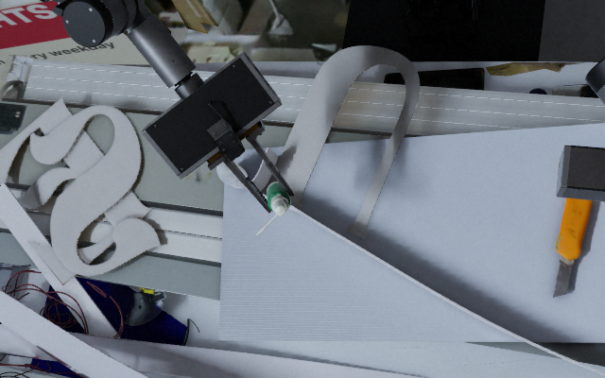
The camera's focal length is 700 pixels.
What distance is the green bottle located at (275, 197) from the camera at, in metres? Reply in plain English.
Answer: The green bottle located at (275, 197) lies at roughly 0.900m from the camera.
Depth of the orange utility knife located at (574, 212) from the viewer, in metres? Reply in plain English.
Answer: The estimated depth of the orange utility knife located at (574, 212) from the camera is 0.963m.
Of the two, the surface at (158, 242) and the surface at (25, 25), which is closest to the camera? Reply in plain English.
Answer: In the comparison between the surface at (158, 242) and the surface at (25, 25), the closer to the camera is the surface at (158, 242).
